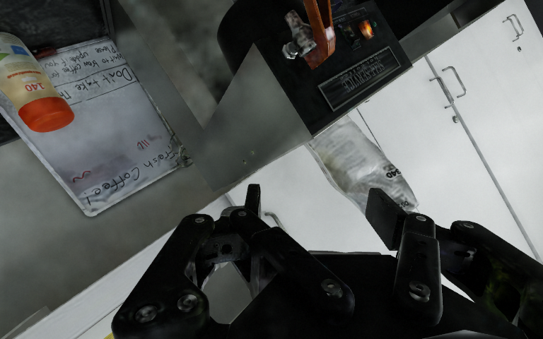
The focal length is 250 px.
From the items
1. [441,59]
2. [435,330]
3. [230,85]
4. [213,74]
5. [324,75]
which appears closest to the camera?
[435,330]

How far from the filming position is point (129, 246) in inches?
25.18

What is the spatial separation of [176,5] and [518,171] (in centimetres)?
123.7

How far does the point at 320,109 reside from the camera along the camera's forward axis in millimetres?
258

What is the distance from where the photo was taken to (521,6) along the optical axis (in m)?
1.345

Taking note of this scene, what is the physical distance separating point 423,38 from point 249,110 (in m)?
1.640

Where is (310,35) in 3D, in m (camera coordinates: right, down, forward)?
(0.035, -0.119, 0.224)

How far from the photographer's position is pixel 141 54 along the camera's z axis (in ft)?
1.588

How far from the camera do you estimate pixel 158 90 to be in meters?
0.528

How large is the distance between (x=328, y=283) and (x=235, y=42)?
0.332m

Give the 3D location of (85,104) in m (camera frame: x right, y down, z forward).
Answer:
(-0.432, -0.150, 0.582)

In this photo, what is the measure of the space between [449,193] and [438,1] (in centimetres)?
78.2

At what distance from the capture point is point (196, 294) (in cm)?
7.3

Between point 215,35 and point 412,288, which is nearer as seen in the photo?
point 412,288

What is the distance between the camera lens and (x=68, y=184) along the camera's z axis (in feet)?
1.901

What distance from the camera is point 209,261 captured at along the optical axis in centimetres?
11.2

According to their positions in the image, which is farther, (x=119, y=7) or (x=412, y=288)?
(x=119, y=7)
